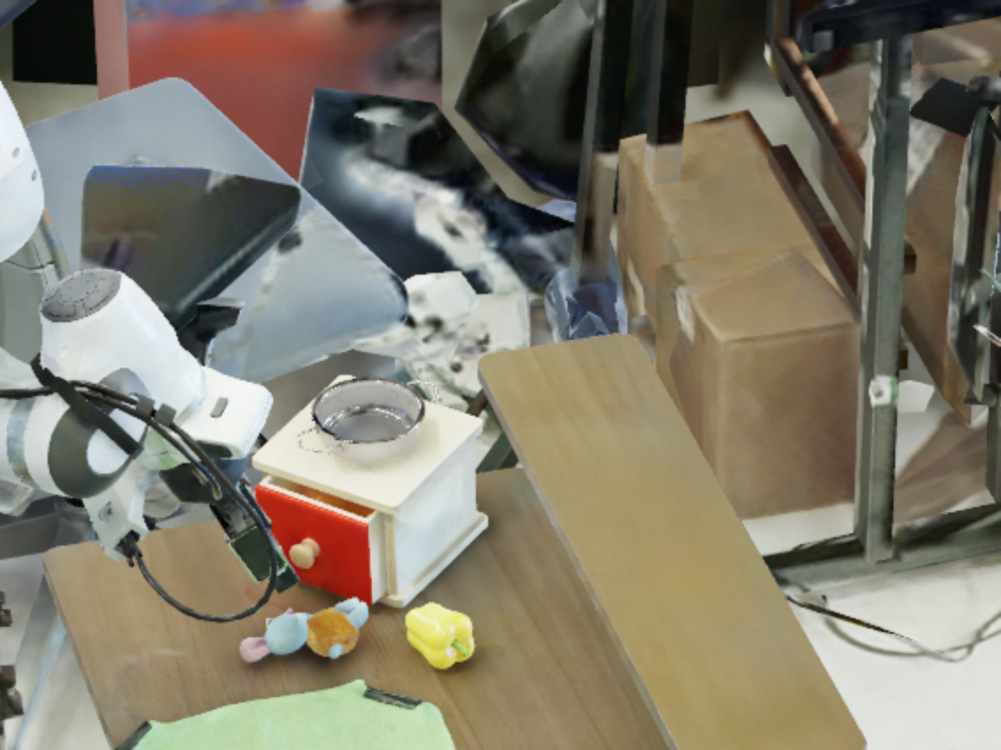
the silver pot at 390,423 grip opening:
0.10 meters
